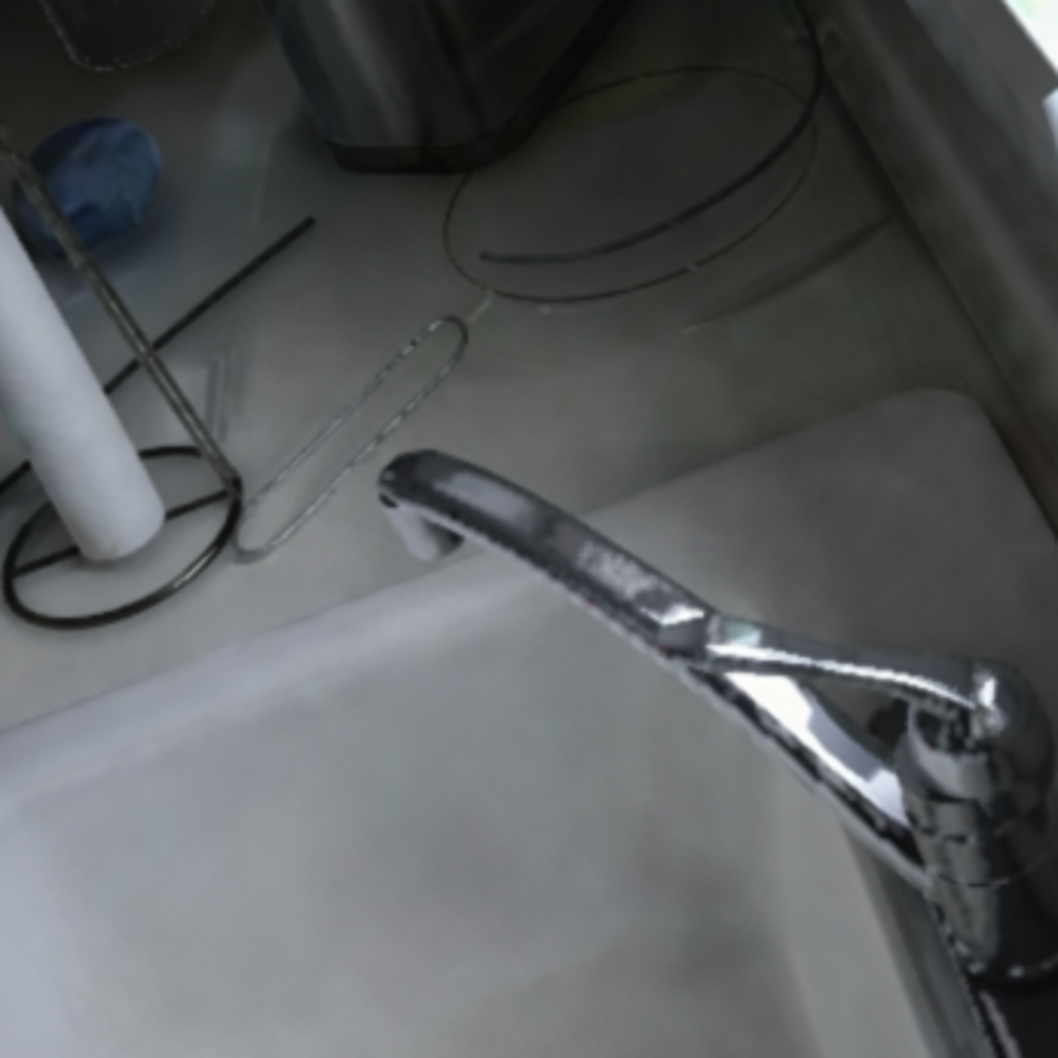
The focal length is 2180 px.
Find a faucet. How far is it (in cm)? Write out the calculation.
Position in the image: (958, 738)
Opposite edges: (752, 621), (1057, 770)
Size in the image = √((1057 - 752)² + (770 - 621)²) = 339 px
Physical size ≈ 10.7 cm
Depth = focal length × physical size / size in the image = 2180 × 10.7 / 339 = 68.8 cm
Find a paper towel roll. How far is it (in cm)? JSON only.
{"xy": [16, 307], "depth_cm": 98.0}
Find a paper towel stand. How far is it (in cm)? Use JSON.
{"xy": [230, 478], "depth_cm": 109.6}
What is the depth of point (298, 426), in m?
1.12
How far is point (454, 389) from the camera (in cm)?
110.5
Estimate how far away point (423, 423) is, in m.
1.09
